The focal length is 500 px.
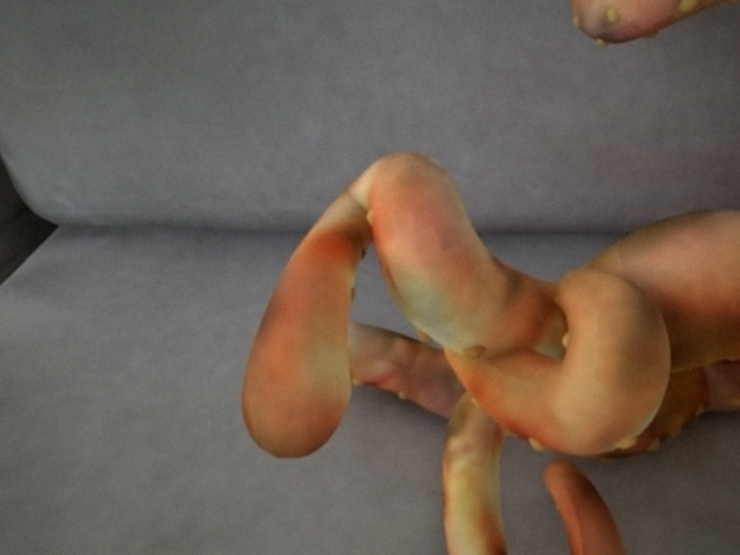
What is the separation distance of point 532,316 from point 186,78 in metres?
0.359

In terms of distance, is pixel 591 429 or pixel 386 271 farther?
pixel 386 271

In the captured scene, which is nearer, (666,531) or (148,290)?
(666,531)

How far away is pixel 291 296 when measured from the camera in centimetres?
14.8

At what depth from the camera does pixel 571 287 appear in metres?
0.170

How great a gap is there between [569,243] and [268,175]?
293mm

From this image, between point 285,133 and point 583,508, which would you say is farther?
point 285,133

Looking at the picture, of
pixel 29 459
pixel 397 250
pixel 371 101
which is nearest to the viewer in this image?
pixel 397 250

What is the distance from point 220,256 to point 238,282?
0.048m

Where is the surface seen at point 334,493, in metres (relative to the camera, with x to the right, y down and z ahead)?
(-0.020, 0.123, 0.287)

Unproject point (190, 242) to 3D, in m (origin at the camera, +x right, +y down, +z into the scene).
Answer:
(-0.174, -0.034, 0.496)

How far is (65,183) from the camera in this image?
0.483 metres

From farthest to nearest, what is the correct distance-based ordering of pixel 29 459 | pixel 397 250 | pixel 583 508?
pixel 29 459 → pixel 583 508 → pixel 397 250

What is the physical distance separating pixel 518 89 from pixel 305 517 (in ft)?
1.133

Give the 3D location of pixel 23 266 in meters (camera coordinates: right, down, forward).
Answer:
(-0.321, -0.010, 0.484)

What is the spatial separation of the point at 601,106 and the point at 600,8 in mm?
167

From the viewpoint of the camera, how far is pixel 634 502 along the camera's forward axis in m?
0.274

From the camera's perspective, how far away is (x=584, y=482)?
0.710 ft

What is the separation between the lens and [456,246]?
171 millimetres

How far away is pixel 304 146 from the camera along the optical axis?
437 millimetres

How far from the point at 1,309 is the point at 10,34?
0.222 m

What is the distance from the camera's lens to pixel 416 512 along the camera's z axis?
27.6cm

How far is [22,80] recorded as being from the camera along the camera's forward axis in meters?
0.435
